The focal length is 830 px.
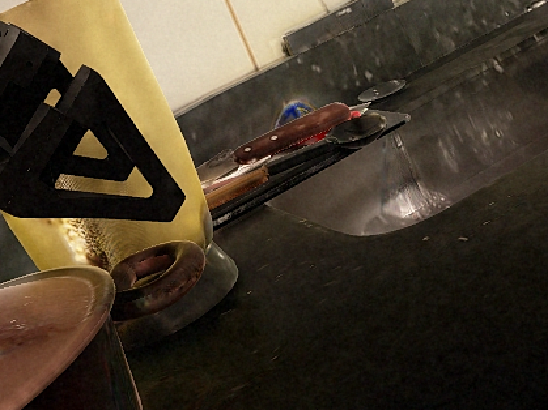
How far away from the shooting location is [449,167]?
84.9 centimetres

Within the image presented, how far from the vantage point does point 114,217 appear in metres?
0.365

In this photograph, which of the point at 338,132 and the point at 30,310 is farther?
the point at 338,132

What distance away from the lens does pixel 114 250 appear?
0.518m

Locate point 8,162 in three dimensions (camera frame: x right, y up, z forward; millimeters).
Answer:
(-104, 17, 325)

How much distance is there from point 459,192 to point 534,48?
0.584 ft

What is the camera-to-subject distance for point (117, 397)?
394 millimetres

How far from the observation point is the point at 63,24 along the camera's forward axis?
19.10 inches

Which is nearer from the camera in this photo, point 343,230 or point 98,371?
point 98,371

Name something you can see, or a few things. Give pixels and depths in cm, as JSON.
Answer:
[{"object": "knife", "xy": [256, 150], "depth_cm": 79.8}, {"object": "wooden handled ladle", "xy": [361, 129], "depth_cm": 76.2}, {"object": "black rectangular block", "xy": [305, 35], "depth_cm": 90.0}, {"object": "black spatula", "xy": [268, 192], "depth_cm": 71.4}]

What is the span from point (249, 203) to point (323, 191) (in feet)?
0.389

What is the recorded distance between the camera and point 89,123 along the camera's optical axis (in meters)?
0.337

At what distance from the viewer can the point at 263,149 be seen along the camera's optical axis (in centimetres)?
79.9

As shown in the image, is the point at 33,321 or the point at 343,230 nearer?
the point at 33,321

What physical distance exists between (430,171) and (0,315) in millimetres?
536

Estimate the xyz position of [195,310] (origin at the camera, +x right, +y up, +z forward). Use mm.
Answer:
(-52, -69, 546)

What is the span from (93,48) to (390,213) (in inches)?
16.14

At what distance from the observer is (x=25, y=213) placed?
33.4cm
